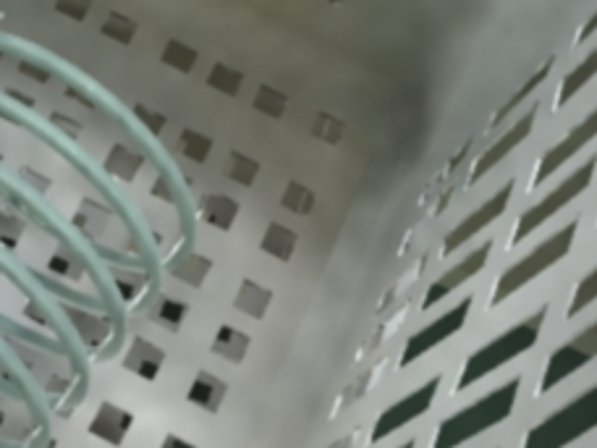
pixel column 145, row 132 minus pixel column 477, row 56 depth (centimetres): -9
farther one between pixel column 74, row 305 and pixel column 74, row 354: pixel column 74, row 305
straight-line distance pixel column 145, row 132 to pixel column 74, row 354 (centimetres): 7
